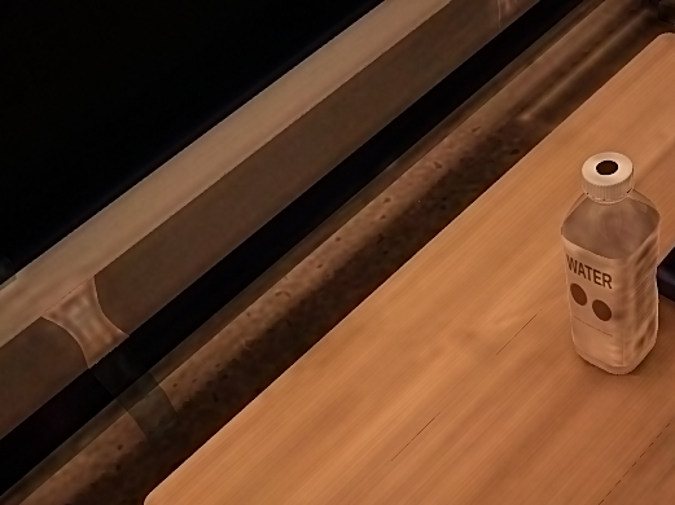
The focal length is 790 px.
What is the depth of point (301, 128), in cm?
108.9
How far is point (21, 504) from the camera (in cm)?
130.9
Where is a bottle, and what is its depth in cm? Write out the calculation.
Pixel: (616, 332)
Endpoints: (566, 281), (656, 281)
Span in pixels = 656 − 566 = 90 px
Actual span ≈ 6.9 cm
Distance from the camera = focal length × actual span / span in pixels = 790 × 6.9 / 90 = 60.6 cm
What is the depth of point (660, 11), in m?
1.697
